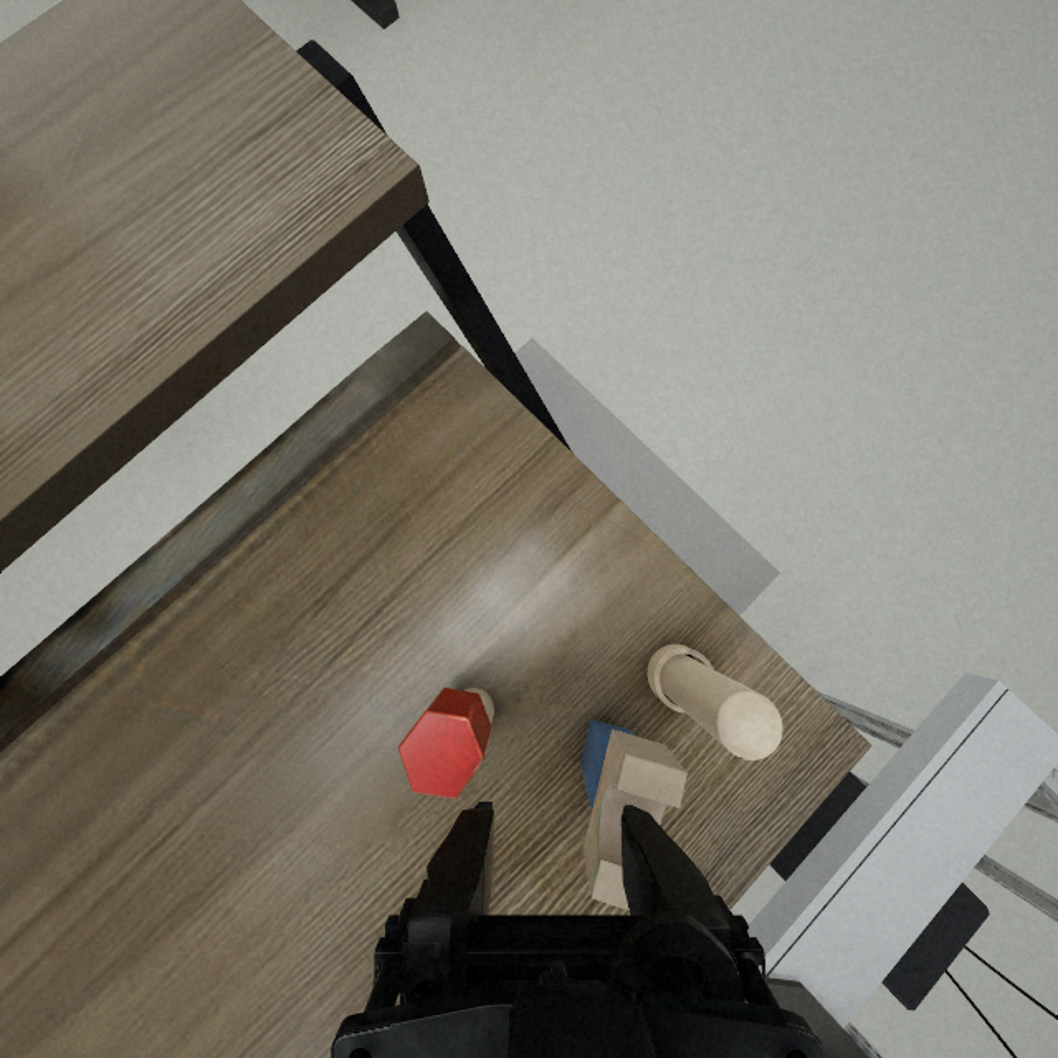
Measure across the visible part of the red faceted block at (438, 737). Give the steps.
True size ≈ 3.8 cm
Endpoints: (416, 722), (479, 766)
Size in pixels = √((479 - 416)² + (766 - 722)²) = 77 px
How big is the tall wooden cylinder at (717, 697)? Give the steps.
True size ≈ 7.5 cm
Endpoints: (671, 657), (775, 748)
Size in pixels = √((775 - 671)² + (748 - 657)²) = 138 px
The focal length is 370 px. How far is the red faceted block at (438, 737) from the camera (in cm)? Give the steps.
Depth = focal length × true size / size in pixels = 370 × 3.8 / 77 = 18.3 cm
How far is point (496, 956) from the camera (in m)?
0.094
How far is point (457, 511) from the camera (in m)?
0.268
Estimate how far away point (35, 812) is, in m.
0.244
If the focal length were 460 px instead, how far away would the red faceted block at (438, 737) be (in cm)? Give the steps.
Depth = focal length × true size / size in pixels = 460 × 3.8 / 77 = 22.7 cm
